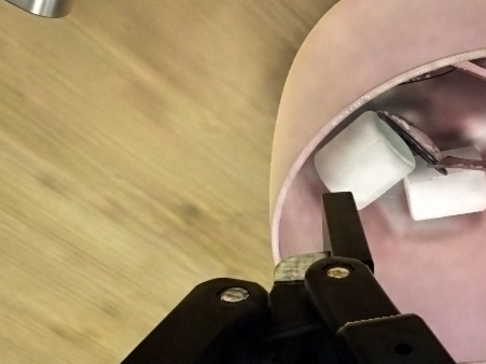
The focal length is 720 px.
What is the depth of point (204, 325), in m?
0.11
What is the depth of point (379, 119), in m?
0.28
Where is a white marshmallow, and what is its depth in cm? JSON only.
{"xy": [366, 151], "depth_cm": 26.3}
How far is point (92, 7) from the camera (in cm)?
26.4
